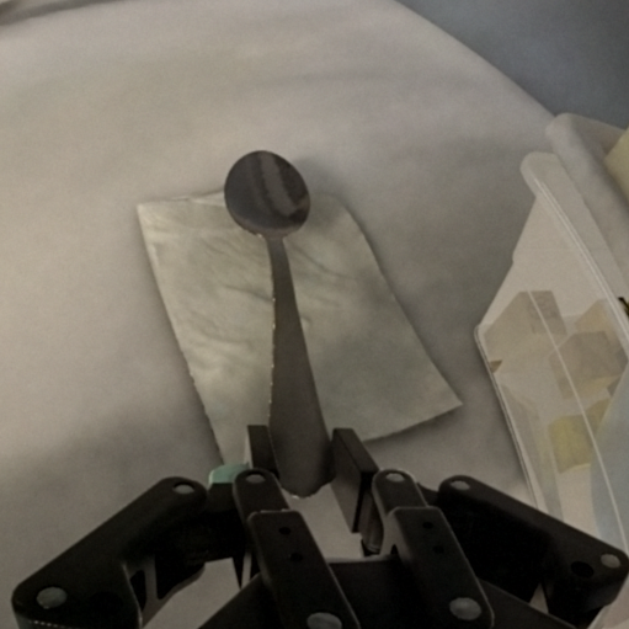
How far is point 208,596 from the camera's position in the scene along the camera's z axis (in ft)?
0.571

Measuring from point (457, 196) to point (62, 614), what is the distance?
14.31 inches

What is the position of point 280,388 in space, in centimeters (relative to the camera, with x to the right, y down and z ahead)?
(-1.3, 2.7, 17.6)

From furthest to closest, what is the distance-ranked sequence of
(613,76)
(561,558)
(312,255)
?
(613,76) → (312,255) → (561,558)

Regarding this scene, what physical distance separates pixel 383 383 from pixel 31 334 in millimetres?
189

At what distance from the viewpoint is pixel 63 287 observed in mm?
244

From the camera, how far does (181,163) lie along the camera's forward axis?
1.049ft

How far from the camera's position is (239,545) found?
11.3cm

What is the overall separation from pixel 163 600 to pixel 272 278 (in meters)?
0.140

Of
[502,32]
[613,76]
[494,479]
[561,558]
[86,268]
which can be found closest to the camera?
[561,558]

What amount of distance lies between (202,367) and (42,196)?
174mm

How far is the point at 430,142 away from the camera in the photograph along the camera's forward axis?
0.397 meters

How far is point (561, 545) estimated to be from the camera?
0.094 m

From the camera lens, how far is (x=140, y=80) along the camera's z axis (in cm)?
38.0

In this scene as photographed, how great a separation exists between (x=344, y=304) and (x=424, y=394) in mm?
67

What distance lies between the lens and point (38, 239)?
259 mm

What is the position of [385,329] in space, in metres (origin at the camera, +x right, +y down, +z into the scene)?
(0.040, 0.008, 0.268)

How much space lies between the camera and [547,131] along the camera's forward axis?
0.211m

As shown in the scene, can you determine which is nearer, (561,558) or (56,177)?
(561,558)

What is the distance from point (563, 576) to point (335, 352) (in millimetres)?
178

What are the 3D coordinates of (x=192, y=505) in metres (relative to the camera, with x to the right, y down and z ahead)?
(-0.027, 0.044, 0.103)

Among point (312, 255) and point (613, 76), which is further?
point (613, 76)

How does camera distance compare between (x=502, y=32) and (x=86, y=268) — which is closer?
(x=86, y=268)
